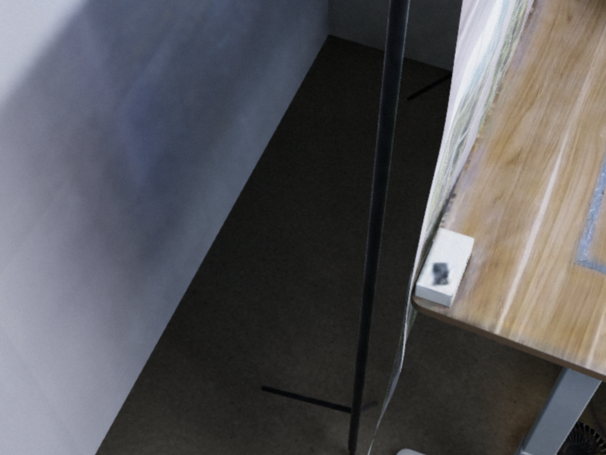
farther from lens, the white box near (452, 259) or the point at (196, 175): point at (196, 175)
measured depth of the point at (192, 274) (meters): 2.7
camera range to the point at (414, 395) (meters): 2.5
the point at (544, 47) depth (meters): 2.1
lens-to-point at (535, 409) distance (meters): 2.5
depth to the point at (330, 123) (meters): 3.1
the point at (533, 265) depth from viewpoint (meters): 1.7
